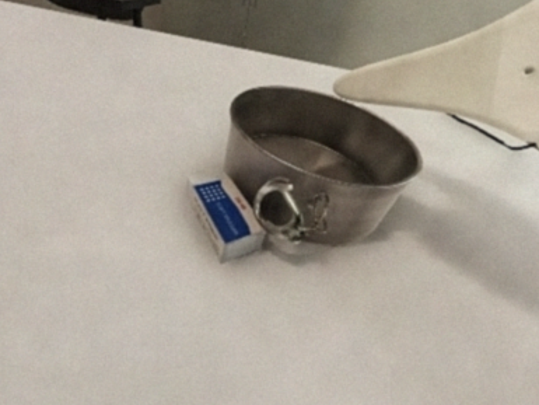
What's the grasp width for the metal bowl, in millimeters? 68 mm
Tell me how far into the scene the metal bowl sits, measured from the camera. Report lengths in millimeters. 158 mm
